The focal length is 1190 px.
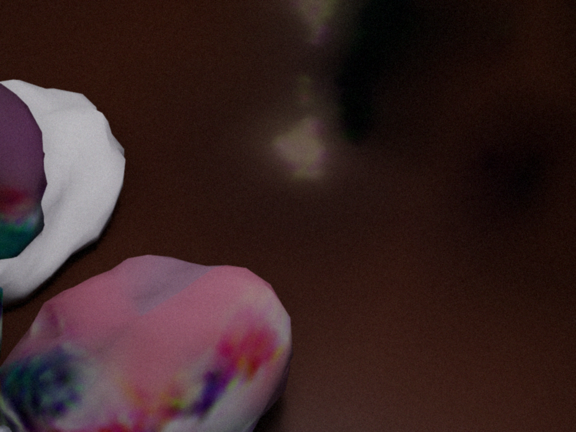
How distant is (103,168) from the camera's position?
937mm

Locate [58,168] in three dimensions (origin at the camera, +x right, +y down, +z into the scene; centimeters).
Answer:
(-17.6, -3.7, 91.5)

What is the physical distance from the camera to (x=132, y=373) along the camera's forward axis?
73.5 cm

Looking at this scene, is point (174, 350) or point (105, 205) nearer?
point (174, 350)

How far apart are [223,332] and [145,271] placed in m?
0.072

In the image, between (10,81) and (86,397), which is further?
(10,81)

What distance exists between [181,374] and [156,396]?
21 mm

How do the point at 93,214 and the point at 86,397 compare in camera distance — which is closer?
the point at 86,397

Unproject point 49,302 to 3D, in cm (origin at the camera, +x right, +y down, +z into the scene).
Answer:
(-15.6, 5.6, 77.7)

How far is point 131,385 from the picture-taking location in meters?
0.731

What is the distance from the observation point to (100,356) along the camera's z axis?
74.2 centimetres

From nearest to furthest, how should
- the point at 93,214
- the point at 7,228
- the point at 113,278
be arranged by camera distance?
the point at 113,278 → the point at 7,228 → the point at 93,214

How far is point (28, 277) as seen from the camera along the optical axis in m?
0.887

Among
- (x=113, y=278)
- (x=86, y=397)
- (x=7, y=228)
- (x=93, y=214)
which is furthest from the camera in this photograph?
(x=93, y=214)

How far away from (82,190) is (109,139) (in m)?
0.060

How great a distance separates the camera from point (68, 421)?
0.725 m

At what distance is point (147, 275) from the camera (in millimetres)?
785

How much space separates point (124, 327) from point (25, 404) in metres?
0.077

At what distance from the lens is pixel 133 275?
0.784 metres

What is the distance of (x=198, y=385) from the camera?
739 mm

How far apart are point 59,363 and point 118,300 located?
0.058m

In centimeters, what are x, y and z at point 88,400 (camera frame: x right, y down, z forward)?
(-12.3, 11.3, 72.9)

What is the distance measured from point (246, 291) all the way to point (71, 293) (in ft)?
0.375
